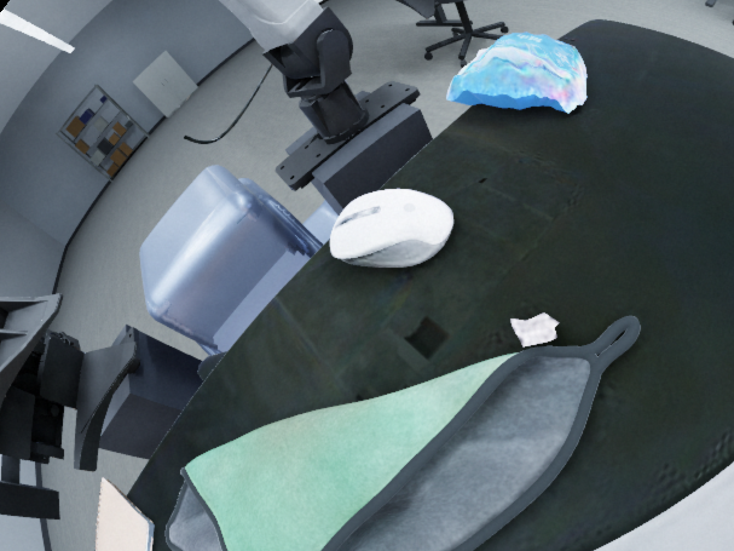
(1) 6 inches: is the white computer mouse wider than that? (yes/no)
Solution: no
(2) Depth to the blue tissue pack, please. Use a full sentence.
Solution: The blue tissue pack has a depth from the camera of 10.1 inches.
